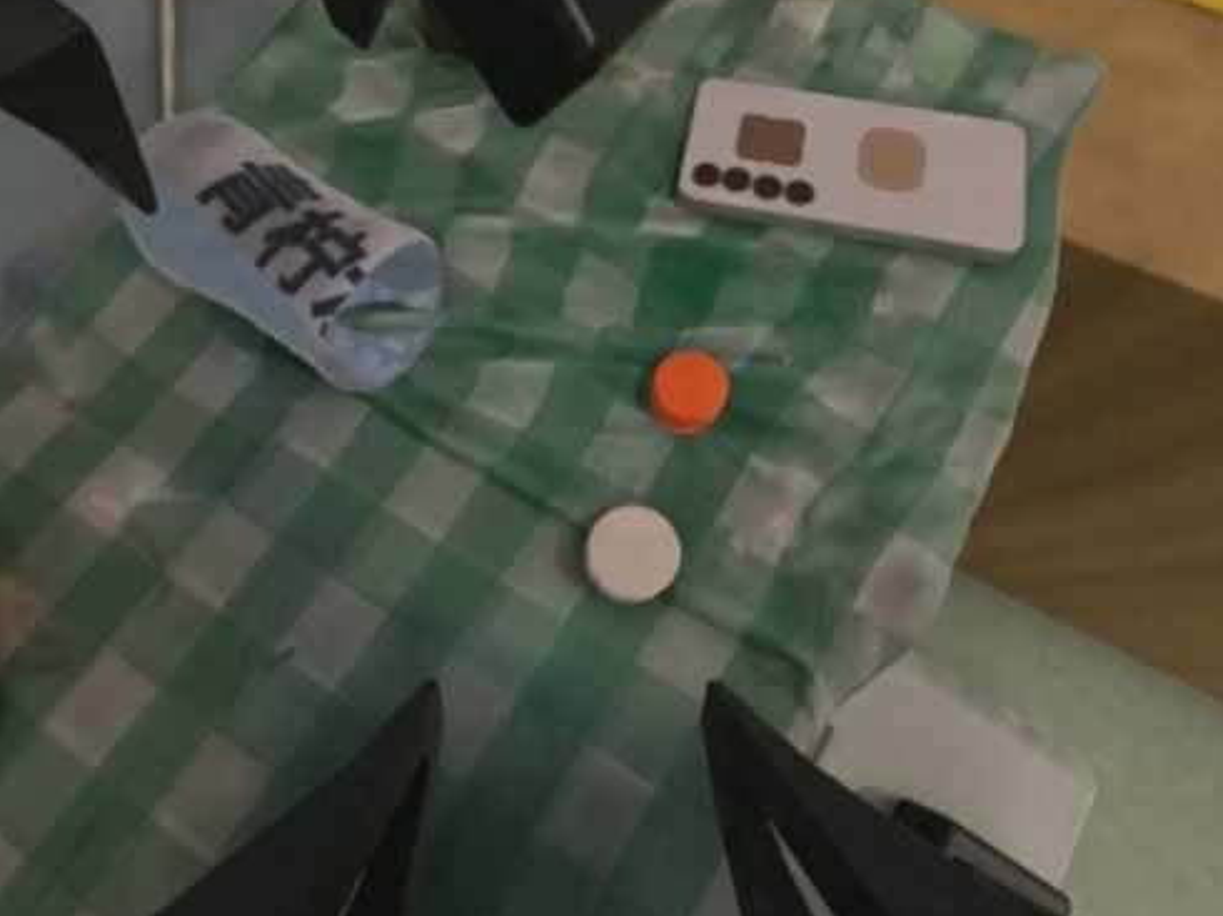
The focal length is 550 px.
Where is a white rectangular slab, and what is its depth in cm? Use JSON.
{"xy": [944, 193], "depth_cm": 26.5}
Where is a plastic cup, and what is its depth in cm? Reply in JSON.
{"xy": [305, 268], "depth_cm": 19.5}
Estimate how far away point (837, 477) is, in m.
0.236
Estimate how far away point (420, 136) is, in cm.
28.9
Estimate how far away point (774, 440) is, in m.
0.243
